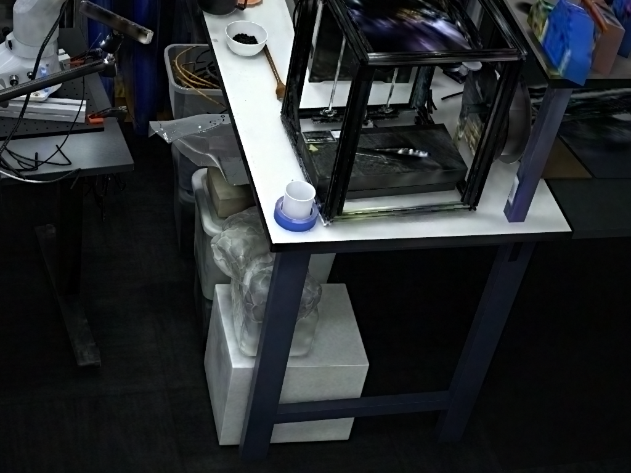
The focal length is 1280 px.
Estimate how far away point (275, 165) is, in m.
3.13
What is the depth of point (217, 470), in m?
3.51
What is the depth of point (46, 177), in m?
3.10
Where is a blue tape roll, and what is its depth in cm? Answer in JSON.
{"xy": [289, 226], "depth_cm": 295.4}
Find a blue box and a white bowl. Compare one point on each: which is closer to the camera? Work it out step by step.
Blue box: at (564, 35), depth ≈ 273.3 cm
White bowl: at (241, 26), depth ≈ 349.1 cm
Depths: 273.3 < 349.1
Closer to the camera: blue box
